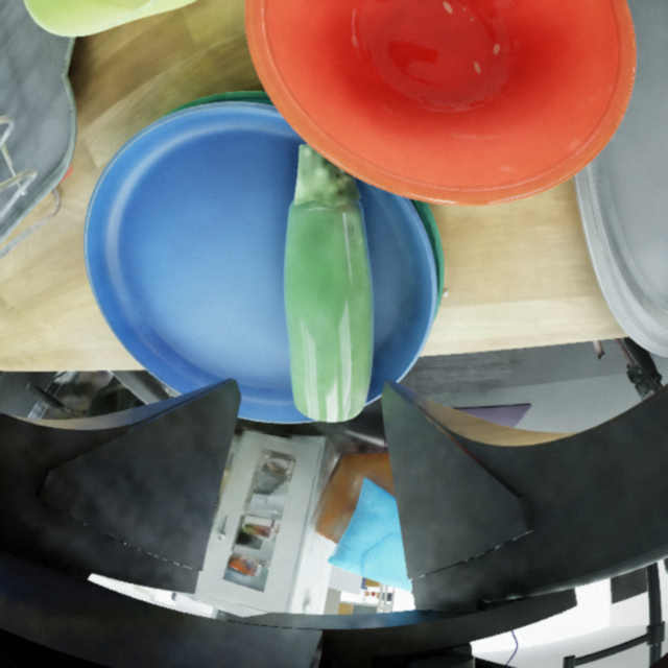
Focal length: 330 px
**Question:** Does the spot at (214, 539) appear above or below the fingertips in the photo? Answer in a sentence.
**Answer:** In the photo, the spot at (214, 539) is below the fingertips.

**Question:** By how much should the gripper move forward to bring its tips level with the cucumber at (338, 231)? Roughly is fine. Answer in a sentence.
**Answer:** Projected onto the approach axis, the distance from the fingertips to the cucumber at (338, 231) comes to 3cm.

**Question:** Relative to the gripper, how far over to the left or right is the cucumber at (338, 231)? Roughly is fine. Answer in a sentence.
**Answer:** Centering the tool tip on the cucumber at (338, 231) calls for a sideways translation of 1cm right.

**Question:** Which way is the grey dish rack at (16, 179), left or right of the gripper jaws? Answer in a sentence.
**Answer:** The grey dish rack at (16, 179) lies to the gripper's left.

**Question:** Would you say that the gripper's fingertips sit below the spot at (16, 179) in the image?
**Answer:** Yes.

